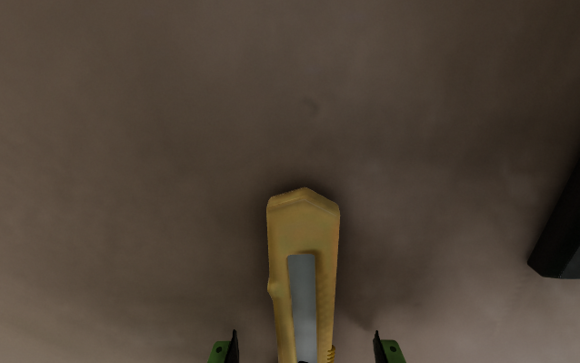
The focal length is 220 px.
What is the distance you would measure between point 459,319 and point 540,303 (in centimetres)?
3.5

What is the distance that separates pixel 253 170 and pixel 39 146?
0.200ft

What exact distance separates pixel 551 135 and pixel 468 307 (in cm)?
8.1

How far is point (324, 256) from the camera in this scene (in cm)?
7.0

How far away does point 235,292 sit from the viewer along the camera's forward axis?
0.10 meters

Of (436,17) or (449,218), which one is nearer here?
(436,17)

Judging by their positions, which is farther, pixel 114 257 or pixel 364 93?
pixel 114 257

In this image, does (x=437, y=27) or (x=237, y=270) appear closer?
(x=437, y=27)

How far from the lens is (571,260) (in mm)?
69

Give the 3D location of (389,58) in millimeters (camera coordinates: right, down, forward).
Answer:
(24, -29, 54)

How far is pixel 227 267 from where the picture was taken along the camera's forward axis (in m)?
0.09

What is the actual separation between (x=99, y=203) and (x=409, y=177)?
0.10 m

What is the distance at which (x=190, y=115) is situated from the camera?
0.205ft

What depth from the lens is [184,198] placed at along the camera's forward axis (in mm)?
75

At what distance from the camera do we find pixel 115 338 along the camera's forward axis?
11.7 centimetres

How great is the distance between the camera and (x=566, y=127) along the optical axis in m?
0.06

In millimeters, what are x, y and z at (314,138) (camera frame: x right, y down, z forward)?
(7, -12, 64)
